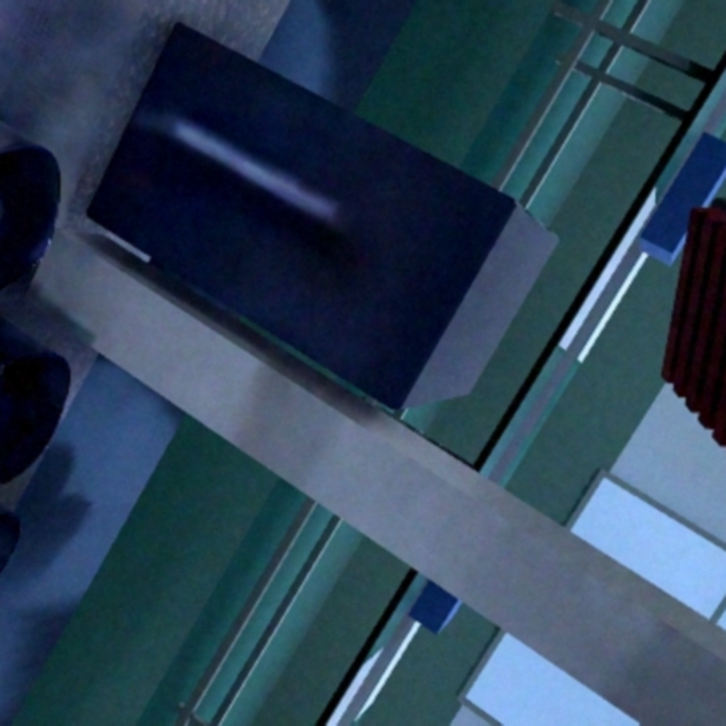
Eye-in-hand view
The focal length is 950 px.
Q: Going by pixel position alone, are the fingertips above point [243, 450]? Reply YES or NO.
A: YES
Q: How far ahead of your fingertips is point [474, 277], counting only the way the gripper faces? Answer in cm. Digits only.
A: 35.0
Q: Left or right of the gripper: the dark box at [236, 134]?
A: left
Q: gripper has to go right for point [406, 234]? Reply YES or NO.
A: YES
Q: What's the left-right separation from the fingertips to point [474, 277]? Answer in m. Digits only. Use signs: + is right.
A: +0.081
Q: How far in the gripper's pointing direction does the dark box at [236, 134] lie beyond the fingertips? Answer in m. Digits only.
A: 0.425
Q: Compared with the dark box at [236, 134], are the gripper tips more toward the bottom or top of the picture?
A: bottom
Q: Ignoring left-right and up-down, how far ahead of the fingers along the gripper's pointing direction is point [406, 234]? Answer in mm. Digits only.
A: 369
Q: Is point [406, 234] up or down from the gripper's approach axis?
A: down
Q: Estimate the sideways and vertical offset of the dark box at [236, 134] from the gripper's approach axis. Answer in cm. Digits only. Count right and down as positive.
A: [-4.7, +5.3]
